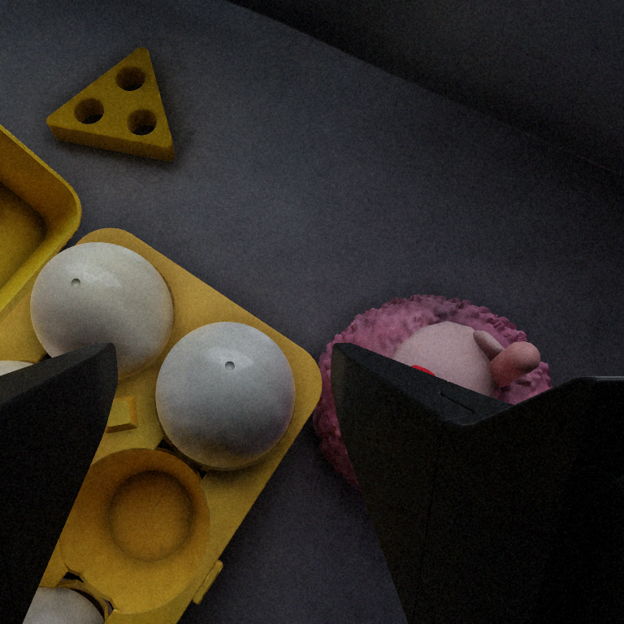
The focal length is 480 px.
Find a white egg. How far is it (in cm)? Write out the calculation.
Location: (245, 415)
Edges: (225, 321), (225, 467)
Size in pixels = 467 - 321 = 146 px
Physical size ≈ 3.9 cm
Depth = focal length · physical size / size in pixels = 480 · 3.9 / 146 = 12.8 cm
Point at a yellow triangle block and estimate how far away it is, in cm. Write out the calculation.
Location: (119, 103)
Edges: (52, 131), (161, 102)
Size in pixels = √((161 - 52)² + (131 - 102)²) = 113 px
Physical size ≈ 4.6 cm
Depth = focal length · physical size / size in pixels = 480 · 4.6 / 113 = 19.5 cm
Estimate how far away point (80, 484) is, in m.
0.093
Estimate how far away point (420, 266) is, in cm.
18.6
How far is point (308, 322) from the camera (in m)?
0.179
